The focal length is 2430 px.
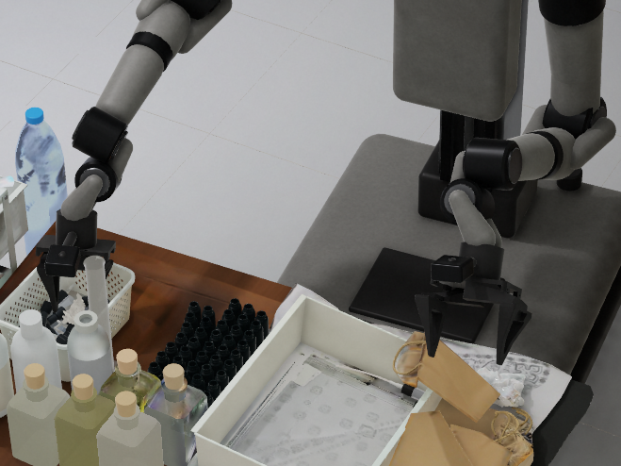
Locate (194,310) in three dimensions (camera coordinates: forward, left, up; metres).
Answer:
(3.377, 0.161, -0.108)

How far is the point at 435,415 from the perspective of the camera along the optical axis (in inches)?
124.93

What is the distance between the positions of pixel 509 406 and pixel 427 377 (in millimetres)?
154

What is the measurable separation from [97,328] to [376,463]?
417 millimetres

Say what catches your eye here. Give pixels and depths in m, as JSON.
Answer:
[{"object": "frosted bottle", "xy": [122, 464], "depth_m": 3.154}]

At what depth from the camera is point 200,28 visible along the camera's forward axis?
3449 mm

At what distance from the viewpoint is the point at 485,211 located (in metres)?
3.09

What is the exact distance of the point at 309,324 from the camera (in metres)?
3.35

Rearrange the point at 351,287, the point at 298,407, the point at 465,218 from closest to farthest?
1. the point at 465,218
2. the point at 298,407
3. the point at 351,287

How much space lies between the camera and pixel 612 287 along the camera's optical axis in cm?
382.2

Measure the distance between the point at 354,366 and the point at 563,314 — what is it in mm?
437

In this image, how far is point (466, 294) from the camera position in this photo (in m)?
3.04

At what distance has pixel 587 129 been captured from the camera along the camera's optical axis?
3.30 m

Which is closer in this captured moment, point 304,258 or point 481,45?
point 481,45

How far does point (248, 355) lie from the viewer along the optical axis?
10.911 feet

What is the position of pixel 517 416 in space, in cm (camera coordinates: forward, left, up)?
(327.5, -27.8, -24.6)

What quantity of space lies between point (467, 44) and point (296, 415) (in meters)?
0.58

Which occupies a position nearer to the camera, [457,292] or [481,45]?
[457,292]
